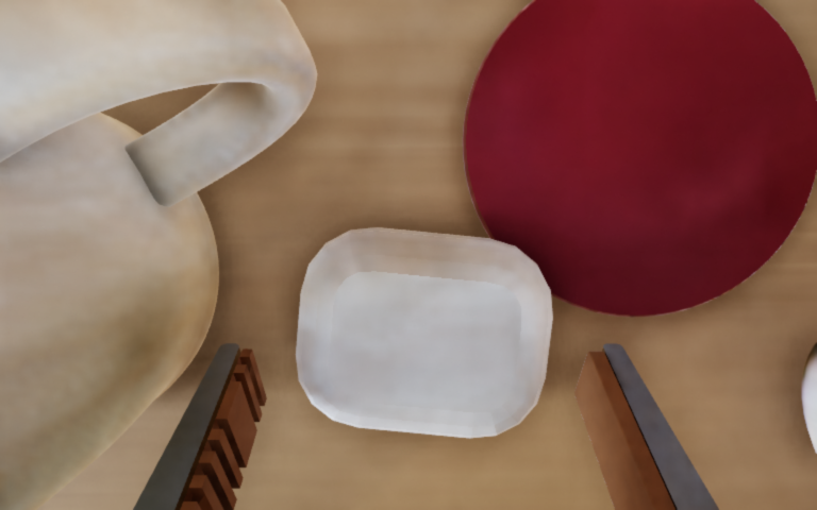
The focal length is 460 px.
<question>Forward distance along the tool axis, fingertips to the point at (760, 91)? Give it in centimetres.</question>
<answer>roughly 4.6 cm</answer>
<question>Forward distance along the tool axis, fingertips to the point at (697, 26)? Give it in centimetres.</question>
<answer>roughly 5.4 cm</answer>
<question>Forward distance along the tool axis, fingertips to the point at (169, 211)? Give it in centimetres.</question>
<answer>roughly 1.0 cm</answer>
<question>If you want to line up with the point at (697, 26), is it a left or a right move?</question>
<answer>right</answer>
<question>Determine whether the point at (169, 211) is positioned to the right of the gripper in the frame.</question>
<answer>no</answer>
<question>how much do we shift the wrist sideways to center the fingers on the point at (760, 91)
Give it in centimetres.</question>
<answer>8.0 cm to the right</answer>
